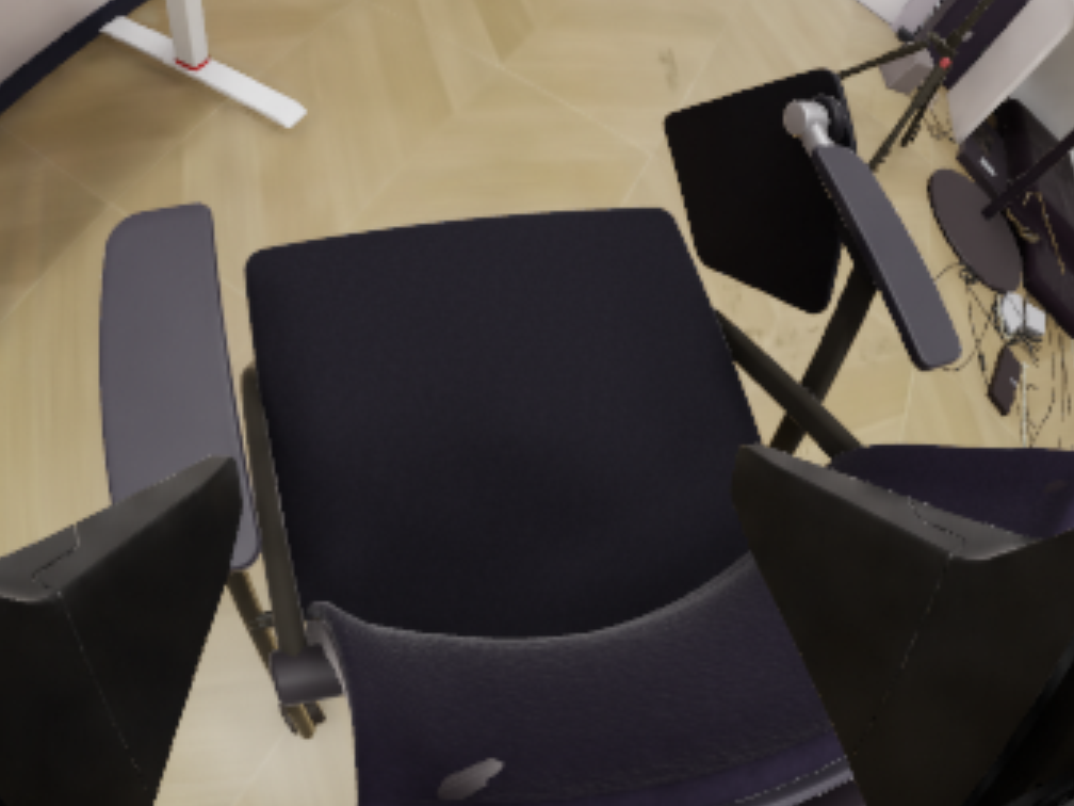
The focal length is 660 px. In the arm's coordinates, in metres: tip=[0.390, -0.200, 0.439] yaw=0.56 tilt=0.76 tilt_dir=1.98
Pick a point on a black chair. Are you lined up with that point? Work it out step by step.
Black chair: pixel (544, 494)
Going straight down, the gripper lands at: (369, 601)
Offset right in the image ≈ 0.142 m
Offset up in the image ≈ 0.086 m
Image right, in the arm's axes = (cos(yaw), sin(yaw)) = (cos(0.56), sin(0.56)) = (0.847, 0.531)
Image up, in the arm's axes = (-sin(yaw), cos(yaw)) = (-0.531, 0.847)
Move = offset right × image right + offset up × image up = 0.142 × (0.847, 0.531) + 0.086 × (-0.531, 0.847) = (0.075, 0.148) m
New position = tip + move = (0.390, -0.200) + (0.075, 0.148) = (0.465, -0.052) m
Length of the move = √(0.075² + 0.148²) = 0.166 m
Lined up (within 0.02 m)? 0.166 ≥ 0.02, so no
